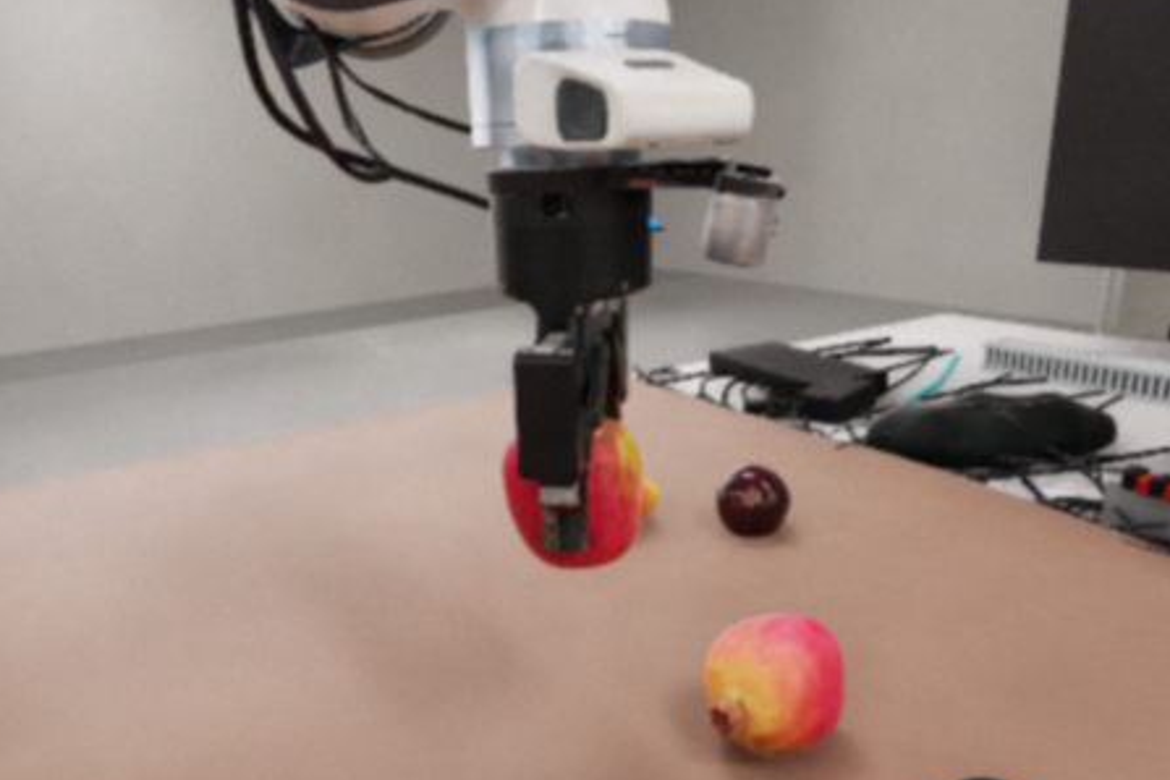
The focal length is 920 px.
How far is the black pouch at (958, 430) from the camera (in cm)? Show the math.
Actual size ≈ 24.9 cm
Endpoints: (867, 430), (1117, 430)
Size in the image = 1117 - 867 = 250 px
Depth = focal length * actual size / size in the image = 920 * 24.9 / 250 = 91.6 cm
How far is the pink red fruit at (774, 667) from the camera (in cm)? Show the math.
Actual size ≈ 7.5 cm
Endpoints: (774, 615), (774, 755)
Size in the image = 755 - 615 = 140 px
Depth = focal length * actual size / size in the image = 920 * 7.5 / 140 = 49.3 cm
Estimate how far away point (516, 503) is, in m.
0.455
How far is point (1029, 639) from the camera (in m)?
0.607
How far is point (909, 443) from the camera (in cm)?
93.8
